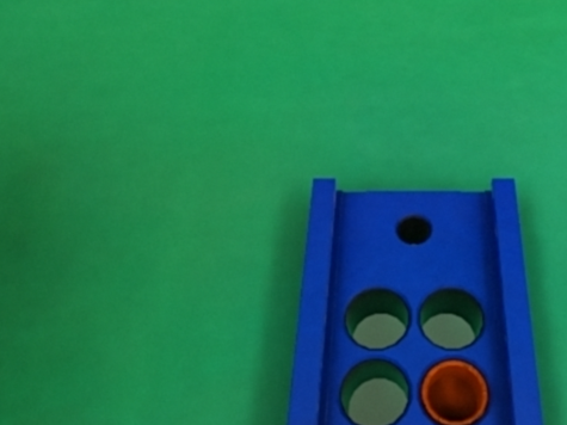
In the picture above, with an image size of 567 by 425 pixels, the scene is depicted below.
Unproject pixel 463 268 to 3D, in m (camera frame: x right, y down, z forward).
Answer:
(0.053, 0.016, 0.145)

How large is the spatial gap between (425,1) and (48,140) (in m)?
0.173

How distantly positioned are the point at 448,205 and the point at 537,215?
0.146 feet

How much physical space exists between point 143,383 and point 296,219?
2.86 inches

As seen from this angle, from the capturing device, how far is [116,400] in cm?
17.4

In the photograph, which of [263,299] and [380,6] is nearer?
[263,299]

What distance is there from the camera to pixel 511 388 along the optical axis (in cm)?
11.9

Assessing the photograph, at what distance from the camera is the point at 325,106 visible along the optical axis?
0.730 ft

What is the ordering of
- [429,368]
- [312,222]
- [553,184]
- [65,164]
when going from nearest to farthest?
[429,368] < [312,222] < [553,184] < [65,164]

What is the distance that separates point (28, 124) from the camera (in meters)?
0.246

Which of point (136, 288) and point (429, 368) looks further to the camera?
point (136, 288)

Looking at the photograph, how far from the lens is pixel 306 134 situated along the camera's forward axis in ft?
0.710

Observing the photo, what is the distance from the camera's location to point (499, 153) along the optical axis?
0.193 metres

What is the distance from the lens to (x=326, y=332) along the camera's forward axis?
14.4cm

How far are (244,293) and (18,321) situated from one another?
0.240 ft

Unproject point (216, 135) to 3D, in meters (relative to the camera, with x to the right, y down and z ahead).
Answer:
(-0.024, -0.030, 0.225)

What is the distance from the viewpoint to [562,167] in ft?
0.603
